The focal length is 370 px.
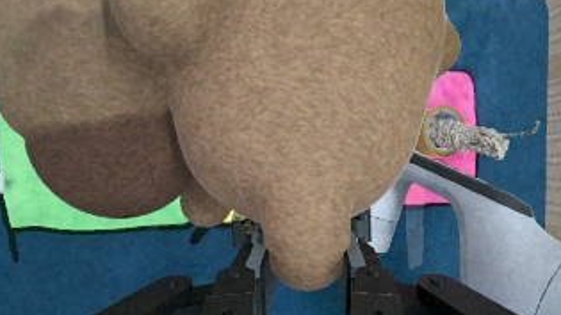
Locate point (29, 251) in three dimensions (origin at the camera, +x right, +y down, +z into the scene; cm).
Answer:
(-39.4, 15.2, 60.0)

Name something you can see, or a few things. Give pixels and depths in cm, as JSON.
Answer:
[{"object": "rope", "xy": [479, 139], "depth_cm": 64.2}]

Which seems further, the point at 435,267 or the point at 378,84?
the point at 435,267

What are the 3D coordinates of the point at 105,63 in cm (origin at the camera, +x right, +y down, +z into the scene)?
(-6.9, -3.7, 15.7)

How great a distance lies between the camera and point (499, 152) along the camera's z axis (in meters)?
0.63

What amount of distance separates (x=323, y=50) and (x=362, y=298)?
0.270 feet

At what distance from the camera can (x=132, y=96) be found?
16.4 centimetres

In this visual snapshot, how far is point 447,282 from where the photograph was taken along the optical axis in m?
0.10

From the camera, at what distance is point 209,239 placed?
0.66m

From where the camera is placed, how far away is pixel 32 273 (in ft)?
1.97

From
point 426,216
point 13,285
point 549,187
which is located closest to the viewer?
point 13,285

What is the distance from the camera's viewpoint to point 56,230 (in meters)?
0.60

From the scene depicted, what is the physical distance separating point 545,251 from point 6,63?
0.39 metres

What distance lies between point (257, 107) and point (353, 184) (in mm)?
46

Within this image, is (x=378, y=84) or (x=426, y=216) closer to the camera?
(x=378, y=84)

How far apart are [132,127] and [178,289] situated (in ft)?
0.29

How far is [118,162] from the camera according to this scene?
0.557 feet

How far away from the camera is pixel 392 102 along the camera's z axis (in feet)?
0.45
